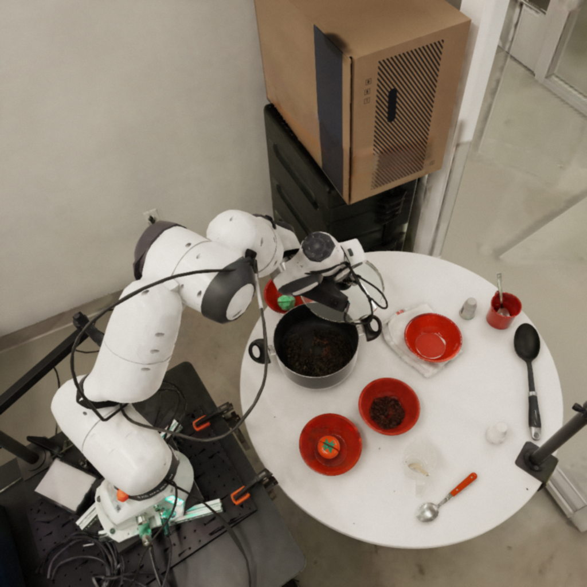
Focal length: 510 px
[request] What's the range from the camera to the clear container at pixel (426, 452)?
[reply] 132 cm
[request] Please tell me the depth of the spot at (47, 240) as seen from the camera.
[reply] 213 cm
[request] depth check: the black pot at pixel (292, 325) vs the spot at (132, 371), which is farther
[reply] the black pot at pixel (292, 325)
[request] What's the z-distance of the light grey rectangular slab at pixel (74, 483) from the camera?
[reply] 119 cm
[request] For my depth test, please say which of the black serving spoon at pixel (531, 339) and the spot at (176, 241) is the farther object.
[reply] the black serving spoon at pixel (531, 339)
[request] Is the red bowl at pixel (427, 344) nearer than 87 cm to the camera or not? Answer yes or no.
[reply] no
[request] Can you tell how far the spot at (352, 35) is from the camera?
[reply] 127 cm
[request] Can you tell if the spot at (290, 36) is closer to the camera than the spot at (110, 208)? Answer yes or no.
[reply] yes
